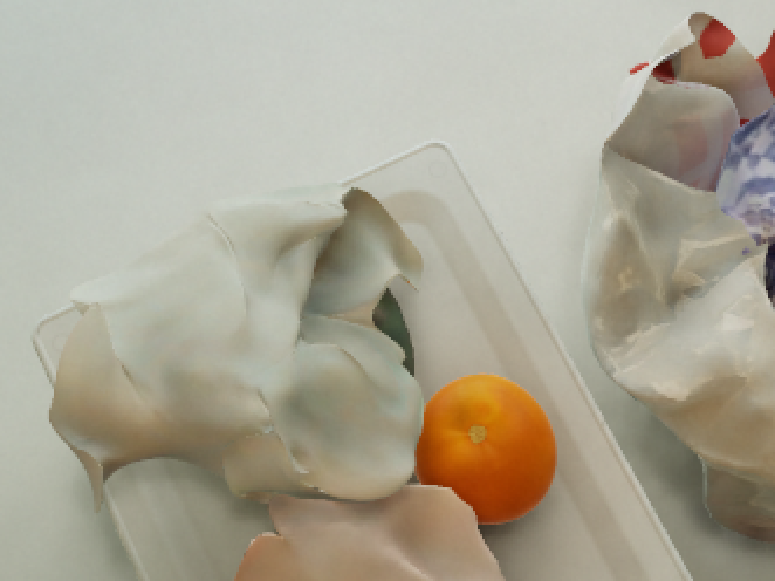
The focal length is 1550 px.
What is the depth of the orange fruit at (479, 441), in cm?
81.1
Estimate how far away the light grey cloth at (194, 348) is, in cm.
78.9
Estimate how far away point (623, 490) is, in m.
0.84
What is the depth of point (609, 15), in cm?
112.6
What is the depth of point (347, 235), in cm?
83.6
